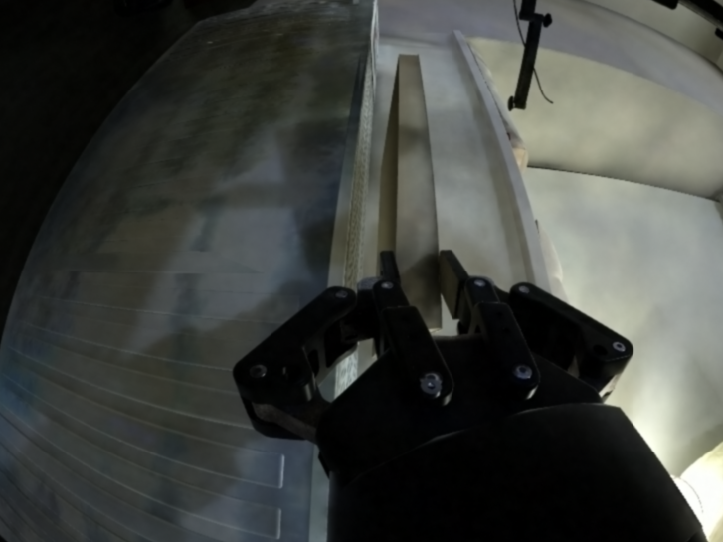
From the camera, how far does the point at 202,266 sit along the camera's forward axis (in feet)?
0.720

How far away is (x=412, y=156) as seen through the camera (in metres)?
0.185

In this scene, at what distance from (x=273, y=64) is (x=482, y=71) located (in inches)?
18.28

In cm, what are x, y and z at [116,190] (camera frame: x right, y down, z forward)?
(-27.3, -8.9, 27.7)

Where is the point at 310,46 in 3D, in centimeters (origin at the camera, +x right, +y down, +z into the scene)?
(-7.4, -32.1, 37.7)

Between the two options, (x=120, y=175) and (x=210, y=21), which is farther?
(x=210, y=21)

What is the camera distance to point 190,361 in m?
0.185

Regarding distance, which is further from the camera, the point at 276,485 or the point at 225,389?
the point at 225,389

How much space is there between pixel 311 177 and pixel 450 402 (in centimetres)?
21.3

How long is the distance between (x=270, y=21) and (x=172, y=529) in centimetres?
70.7

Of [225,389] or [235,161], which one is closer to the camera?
[225,389]

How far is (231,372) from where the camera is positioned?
0.182 meters

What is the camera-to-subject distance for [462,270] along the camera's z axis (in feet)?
0.475

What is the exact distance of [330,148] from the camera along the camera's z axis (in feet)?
0.861

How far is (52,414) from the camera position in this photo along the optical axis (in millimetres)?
169

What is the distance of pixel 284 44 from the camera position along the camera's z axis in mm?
390

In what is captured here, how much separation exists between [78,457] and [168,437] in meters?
0.108

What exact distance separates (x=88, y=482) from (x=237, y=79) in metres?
0.466

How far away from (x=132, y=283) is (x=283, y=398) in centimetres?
22.0

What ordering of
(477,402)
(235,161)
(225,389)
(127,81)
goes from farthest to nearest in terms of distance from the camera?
(127,81) → (235,161) → (225,389) → (477,402)

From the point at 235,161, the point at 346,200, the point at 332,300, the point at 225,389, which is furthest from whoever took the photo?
the point at 235,161

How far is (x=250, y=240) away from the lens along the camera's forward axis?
8.89 inches

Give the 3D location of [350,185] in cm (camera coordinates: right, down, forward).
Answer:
(-0.9, -6.5, 23.9)
